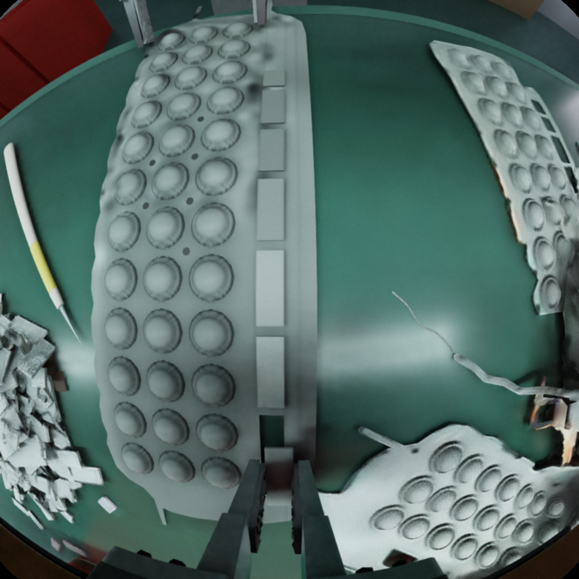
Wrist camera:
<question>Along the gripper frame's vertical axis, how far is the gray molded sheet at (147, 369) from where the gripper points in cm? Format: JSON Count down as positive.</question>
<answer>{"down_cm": -4.2}</answer>
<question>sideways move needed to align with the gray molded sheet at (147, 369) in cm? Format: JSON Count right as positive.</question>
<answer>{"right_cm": -6.1}</answer>
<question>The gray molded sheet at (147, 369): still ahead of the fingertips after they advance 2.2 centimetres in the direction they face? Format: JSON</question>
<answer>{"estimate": false}</answer>
